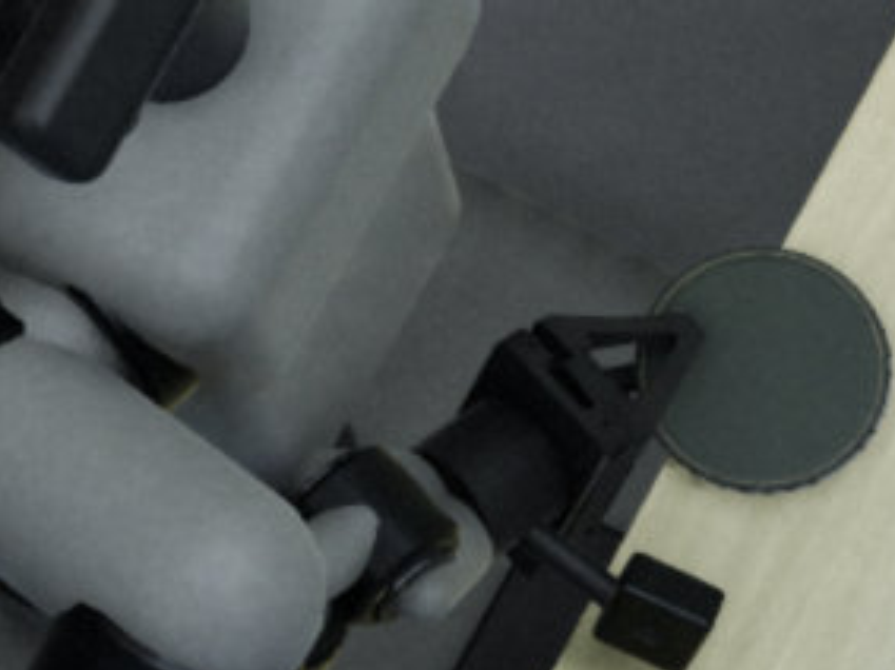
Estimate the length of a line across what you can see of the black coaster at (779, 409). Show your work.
Physical size ≈ 10.6 cm
Edges: (765, 247), (778, 492)
Size in the image = √((778 − 765)² + (492 − 247)²) = 245 px
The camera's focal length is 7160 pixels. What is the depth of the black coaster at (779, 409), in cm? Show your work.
Depth = focal length × physical size ÷ size in the image = 7160 × 10.6 ÷ 245 = 309.8 cm
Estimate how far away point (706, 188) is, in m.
3.766
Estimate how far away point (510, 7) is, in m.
3.795
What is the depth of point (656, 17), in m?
3.788
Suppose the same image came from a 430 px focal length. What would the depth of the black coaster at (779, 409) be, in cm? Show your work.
Depth = focal length × physical size ÷ size in the image = 430 × 10.6 ÷ 245 = 18.6 cm
